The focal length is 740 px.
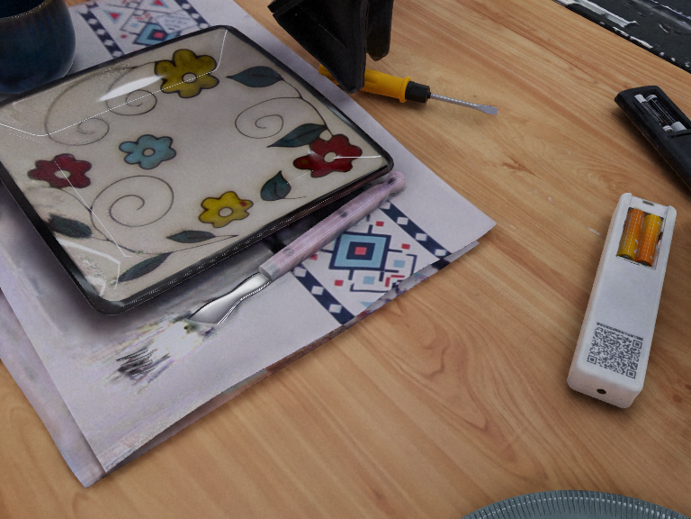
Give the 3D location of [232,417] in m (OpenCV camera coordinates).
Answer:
(-0.059, 0.082, 0.384)

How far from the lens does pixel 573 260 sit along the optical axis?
46.5 cm

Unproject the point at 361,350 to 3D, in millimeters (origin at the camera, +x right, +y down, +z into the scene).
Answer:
(9, 51, 415)

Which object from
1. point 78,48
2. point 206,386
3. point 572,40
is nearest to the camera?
point 206,386

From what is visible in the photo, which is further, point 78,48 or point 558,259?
point 78,48

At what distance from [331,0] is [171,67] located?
13.8cm

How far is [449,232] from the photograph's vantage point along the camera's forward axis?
46.7cm

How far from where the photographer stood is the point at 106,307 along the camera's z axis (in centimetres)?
39.8

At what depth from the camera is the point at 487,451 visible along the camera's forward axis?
1.235 feet

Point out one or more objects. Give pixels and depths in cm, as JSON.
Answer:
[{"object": "white remote control", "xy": [620, 291], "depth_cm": 42.1}, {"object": "pink fork", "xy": [309, 246], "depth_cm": 44.9}, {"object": "yellow screwdriver", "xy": [382, 87], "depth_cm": 55.9}, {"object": "black remote control", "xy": [676, 144], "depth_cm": 51.8}, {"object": "cream square plate", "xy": [222, 140], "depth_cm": 51.1}]

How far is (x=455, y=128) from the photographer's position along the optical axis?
21.61 inches

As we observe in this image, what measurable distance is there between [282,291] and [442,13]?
0.35m

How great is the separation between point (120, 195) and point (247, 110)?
118 millimetres

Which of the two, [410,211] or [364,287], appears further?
[410,211]

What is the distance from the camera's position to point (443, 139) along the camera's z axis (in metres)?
0.54

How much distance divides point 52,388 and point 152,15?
14.48 inches

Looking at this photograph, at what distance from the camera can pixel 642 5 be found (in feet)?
2.21

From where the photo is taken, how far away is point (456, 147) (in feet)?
1.75
